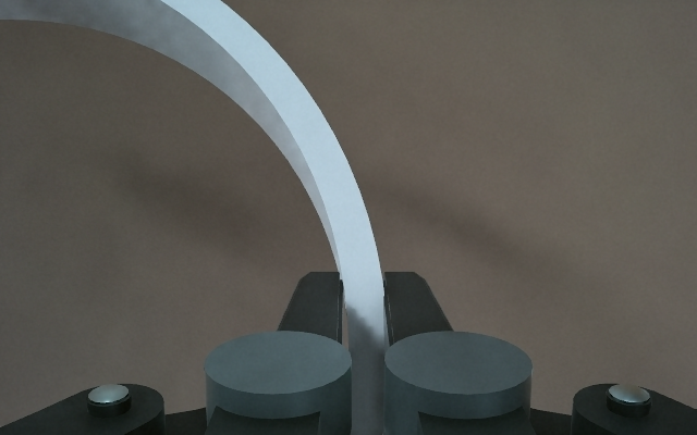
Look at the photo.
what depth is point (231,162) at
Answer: 0.284 m.
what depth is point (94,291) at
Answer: 0.273 m.
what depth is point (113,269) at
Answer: 0.275 m.
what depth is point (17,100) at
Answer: 0.288 m.
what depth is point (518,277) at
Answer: 0.278 m.
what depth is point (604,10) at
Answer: 0.302 m.
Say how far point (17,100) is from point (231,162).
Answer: 0.080 m.
